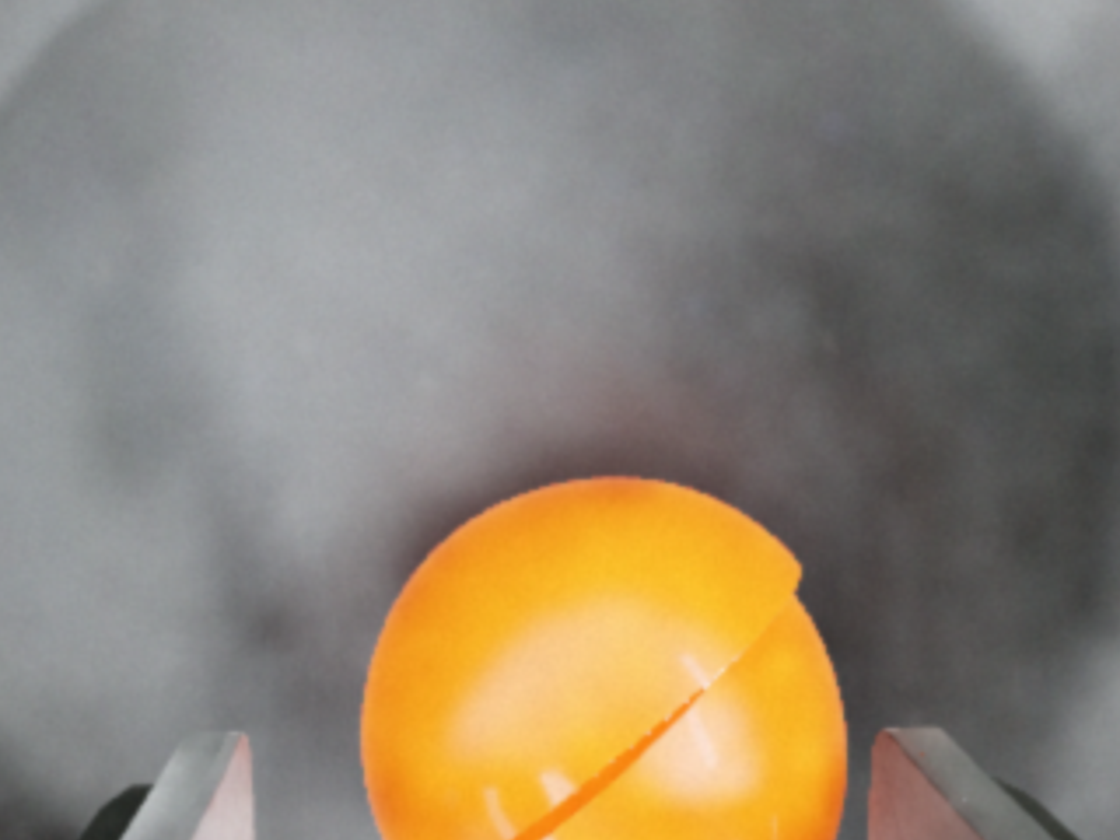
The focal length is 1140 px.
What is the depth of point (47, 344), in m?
0.159
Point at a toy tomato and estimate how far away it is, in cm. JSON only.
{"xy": [677, 719], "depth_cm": 11.6}
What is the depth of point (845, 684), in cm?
16.3
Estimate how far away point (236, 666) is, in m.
0.163
